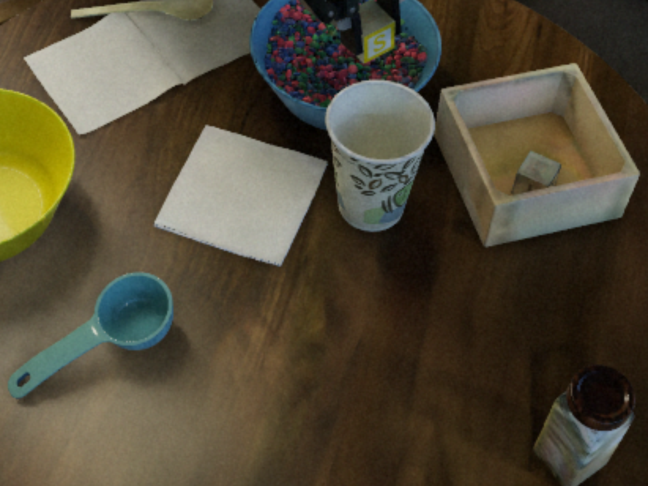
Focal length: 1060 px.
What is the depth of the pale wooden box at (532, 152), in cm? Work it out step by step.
Physical size ≈ 14.6 cm
Endpoints: (451, 170), (617, 134)
Apparent size = √((617 - 451)² + (170 - 134)²) = 170 px
Depth = focal length · physical size / apparent size = 1060 · 14.6 / 170 = 91.0 cm
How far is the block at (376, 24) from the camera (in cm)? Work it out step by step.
Physical size ≈ 3.8 cm
Endpoints: (375, 56), (377, 4)
Apparent size = √((377 - 375)² + (56 - 4)²) = 52 px
Depth = focal length · physical size / apparent size = 1060 · 3.8 / 52 = 77.5 cm
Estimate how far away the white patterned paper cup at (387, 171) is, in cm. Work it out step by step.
Physical size ≈ 12.7 cm
Endpoints: (373, 80), (396, 222)
Apparent size = √((396 - 373)² + (222 - 80)²) = 144 px
Depth = focal length · physical size / apparent size = 1060 · 12.7 / 144 = 93.5 cm
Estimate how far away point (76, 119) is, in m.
1.001
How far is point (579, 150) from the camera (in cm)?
97.8
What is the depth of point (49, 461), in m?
0.803
